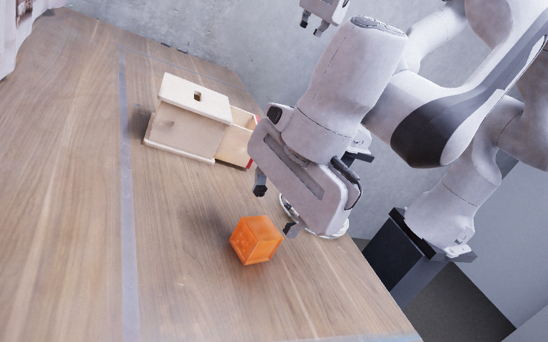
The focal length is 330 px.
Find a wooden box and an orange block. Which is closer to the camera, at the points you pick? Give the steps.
Wooden box: pixel (204, 131), depth ~ 66.9 cm
Orange block: pixel (255, 232), depth ~ 49.5 cm
Comparison: 49.5 < 66.9
Closer: orange block
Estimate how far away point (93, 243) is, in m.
0.415
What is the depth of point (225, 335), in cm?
39.3
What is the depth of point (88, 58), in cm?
88.0
